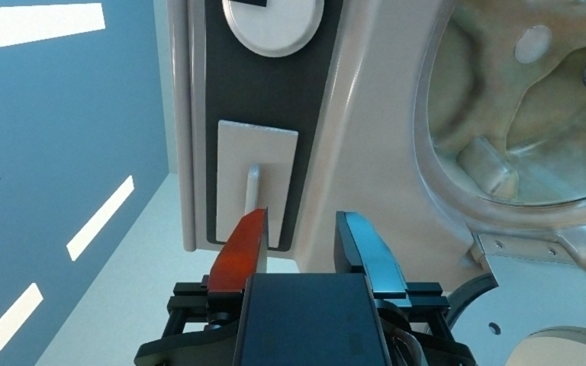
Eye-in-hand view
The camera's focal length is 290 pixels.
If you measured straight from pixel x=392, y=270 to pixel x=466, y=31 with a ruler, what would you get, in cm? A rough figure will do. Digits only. 25
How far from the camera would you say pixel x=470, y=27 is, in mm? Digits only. 241
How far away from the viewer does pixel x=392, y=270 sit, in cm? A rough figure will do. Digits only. 10
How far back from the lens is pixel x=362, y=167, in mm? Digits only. 180
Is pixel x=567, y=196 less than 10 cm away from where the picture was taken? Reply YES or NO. NO
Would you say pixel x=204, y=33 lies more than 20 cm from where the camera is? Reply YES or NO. NO
